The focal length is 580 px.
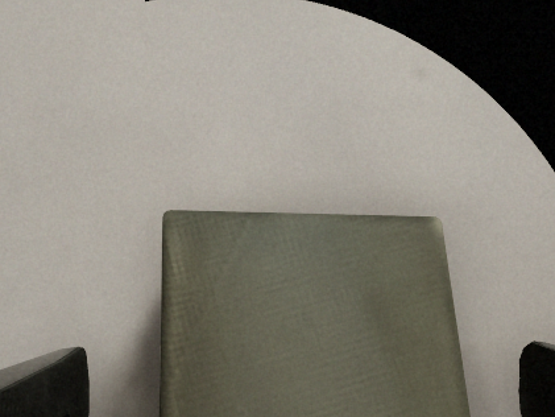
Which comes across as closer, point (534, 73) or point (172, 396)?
point (534, 73)

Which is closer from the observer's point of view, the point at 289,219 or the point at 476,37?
the point at 476,37

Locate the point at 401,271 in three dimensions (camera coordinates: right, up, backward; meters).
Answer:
(0.022, -0.012, -0.108)

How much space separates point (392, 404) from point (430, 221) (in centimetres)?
3.5

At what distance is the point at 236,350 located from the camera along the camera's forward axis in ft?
0.33

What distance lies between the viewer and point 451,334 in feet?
0.34

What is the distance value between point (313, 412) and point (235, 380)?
14mm

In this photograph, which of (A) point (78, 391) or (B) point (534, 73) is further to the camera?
(A) point (78, 391)

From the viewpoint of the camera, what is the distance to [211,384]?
98mm

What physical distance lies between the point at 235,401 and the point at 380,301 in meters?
0.03

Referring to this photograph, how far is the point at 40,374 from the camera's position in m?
0.08

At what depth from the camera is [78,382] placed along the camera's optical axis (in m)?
0.10

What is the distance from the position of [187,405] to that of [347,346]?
29 mm

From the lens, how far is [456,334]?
0.10 metres

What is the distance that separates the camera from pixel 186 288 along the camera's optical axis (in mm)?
104

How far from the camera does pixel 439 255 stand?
11.0 centimetres

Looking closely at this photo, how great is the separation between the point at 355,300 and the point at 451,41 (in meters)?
0.09

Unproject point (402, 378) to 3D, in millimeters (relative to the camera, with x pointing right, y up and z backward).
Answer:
(21, -29, -101)

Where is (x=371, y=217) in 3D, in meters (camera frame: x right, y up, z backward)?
(0.018, -0.002, -0.112)

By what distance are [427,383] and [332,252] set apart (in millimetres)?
27

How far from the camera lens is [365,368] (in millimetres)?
101
